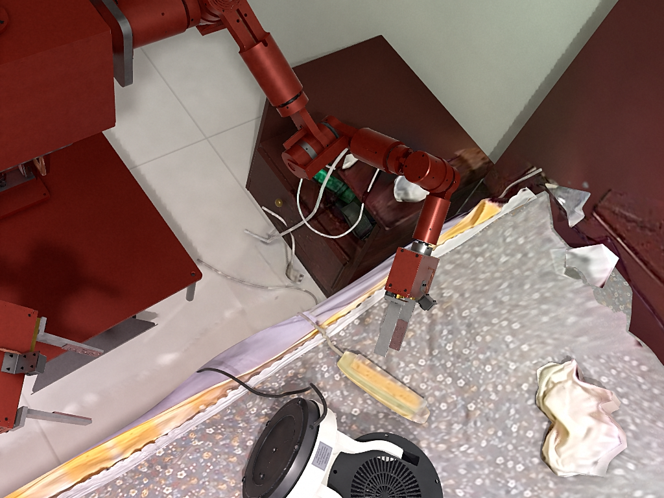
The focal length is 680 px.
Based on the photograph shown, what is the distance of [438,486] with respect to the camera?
1136 millimetres

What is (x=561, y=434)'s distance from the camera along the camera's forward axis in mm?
1225

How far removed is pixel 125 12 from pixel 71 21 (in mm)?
120

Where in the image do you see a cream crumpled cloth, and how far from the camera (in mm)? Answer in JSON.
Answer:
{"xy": [596, 434], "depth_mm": 1211}

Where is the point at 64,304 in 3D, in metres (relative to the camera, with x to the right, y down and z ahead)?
(-0.590, 0.122, 1.501)

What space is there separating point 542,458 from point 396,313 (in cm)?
41.0

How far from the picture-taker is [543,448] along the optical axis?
1246mm

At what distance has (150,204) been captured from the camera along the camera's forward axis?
1672mm

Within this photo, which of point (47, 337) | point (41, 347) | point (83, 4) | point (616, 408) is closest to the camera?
point (47, 337)

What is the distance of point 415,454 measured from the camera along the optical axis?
114.8cm

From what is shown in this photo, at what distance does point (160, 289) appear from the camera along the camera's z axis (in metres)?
1.572

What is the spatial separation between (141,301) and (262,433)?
1.711 ft

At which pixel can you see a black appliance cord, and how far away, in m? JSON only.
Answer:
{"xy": [294, 392], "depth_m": 1.215}

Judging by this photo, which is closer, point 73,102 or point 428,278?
point 73,102

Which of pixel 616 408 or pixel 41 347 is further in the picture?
pixel 41 347

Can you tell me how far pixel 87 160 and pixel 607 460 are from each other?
1.339 m

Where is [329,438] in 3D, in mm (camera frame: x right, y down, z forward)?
(-4, 294, 1055)

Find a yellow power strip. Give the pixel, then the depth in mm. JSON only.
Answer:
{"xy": [347, 364], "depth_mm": 1303}

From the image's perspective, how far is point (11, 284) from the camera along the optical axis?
1495 millimetres

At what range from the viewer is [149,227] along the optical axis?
1.641 metres
